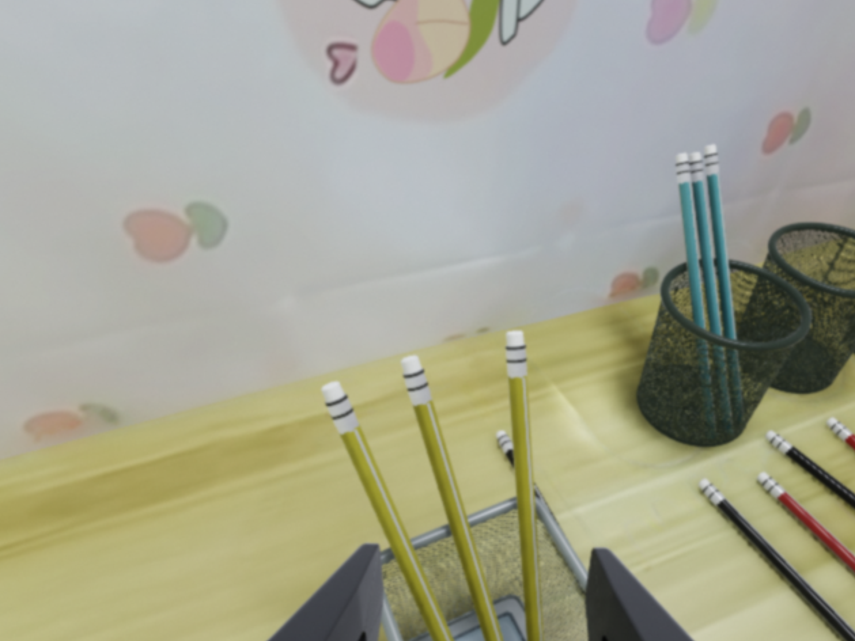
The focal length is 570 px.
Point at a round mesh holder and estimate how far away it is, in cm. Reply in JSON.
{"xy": [797, 360], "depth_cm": 40.0}
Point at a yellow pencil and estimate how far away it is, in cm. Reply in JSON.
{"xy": [427, 417], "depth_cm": 20.9}
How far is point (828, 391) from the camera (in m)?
0.425
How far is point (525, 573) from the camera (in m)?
0.238
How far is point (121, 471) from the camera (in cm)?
35.2
